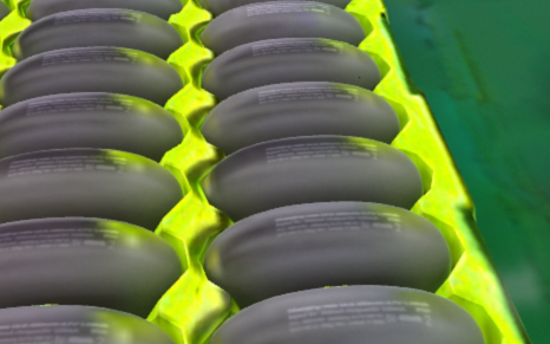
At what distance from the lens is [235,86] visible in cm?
26.1

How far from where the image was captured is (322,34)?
28.5 cm

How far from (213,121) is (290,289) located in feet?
0.24

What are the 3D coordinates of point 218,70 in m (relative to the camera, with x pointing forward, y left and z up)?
(0.262, 0.020, 0.037)

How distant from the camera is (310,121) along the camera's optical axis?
0.23m

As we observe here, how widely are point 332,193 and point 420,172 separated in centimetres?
3.7

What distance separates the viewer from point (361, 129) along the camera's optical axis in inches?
9.40

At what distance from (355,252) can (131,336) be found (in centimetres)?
6.1

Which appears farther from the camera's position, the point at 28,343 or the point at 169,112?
the point at 169,112

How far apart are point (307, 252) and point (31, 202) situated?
3.20 inches

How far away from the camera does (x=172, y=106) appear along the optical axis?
0.835 feet

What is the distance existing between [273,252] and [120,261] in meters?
0.04

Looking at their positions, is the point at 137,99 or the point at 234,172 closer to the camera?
the point at 234,172

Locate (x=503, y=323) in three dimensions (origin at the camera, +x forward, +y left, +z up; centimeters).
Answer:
(17.9, -5.6, -3.7)

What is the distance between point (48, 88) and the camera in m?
0.25

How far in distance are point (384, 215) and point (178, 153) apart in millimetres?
74

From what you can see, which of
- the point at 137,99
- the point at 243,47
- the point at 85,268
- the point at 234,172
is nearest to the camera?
the point at 85,268

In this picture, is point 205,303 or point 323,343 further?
point 205,303

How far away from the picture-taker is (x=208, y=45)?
0.945ft

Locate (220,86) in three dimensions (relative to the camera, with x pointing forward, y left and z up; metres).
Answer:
(0.262, 0.020, 0.031)

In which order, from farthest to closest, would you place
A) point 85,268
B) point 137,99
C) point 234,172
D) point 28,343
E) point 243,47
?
point 243,47 → point 137,99 → point 234,172 → point 85,268 → point 28,343

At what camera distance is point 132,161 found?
215 millimetres

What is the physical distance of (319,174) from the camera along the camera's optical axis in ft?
0.69
